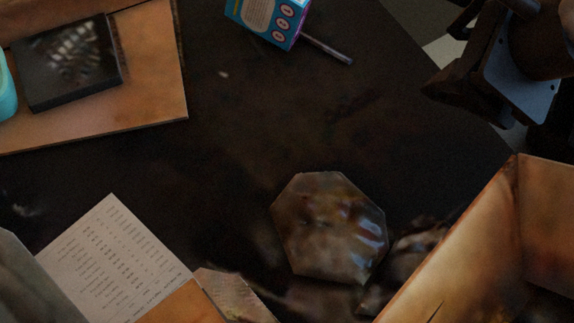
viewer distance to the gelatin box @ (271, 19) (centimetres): 83.6
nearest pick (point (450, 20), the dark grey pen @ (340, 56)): dark grey pen @ (340, 56)
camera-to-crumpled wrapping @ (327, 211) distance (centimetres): 70.0
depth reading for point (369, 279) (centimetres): 71.1
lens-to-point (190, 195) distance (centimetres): 78.8
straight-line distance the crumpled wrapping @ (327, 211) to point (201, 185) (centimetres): 16.0
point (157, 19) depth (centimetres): 92.2
